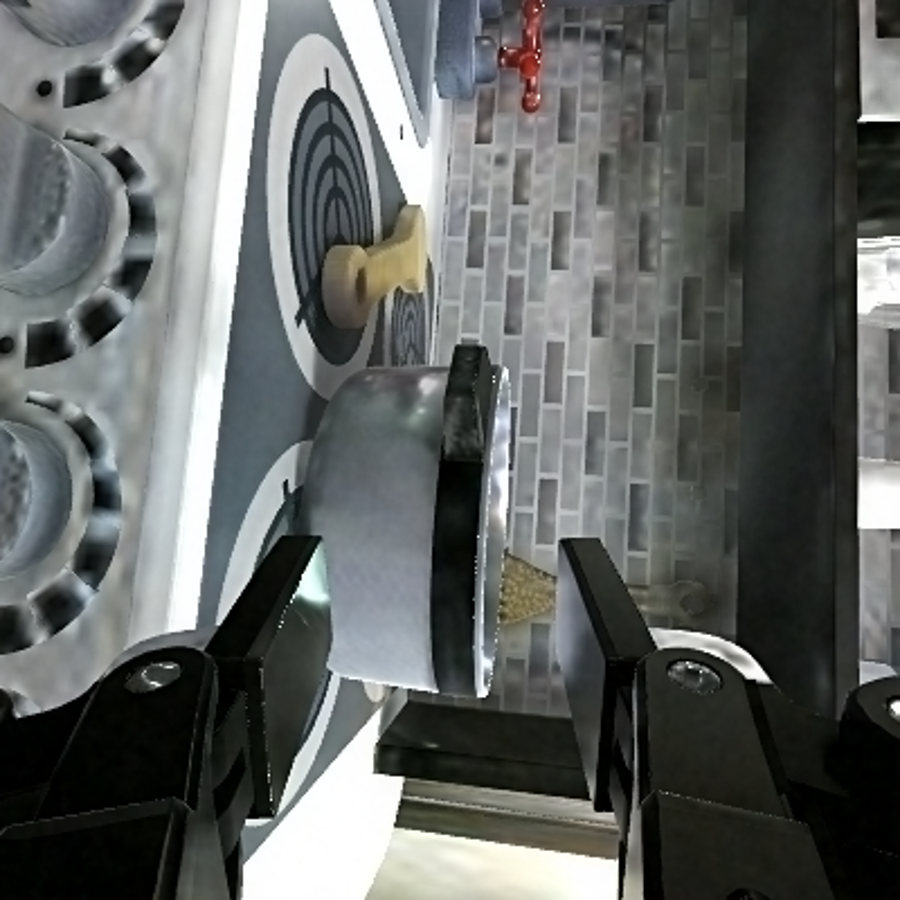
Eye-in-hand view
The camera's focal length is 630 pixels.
[request] If I want the jaws centered on the hob knob at (10, 475) vertically in the wrist view, how far up or down do I go? No need to be exact.
[reply] up: 1 centimeter
[request] How far does the arm still need to advance before the fingertips are even with the red tap handle at (507, 55)? No need to be exact.
[reply] around 32 centimeters
[request] Does the direction the gripper faces take it within 1 centimeter of the grey pot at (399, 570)? True or false?
[reply] false
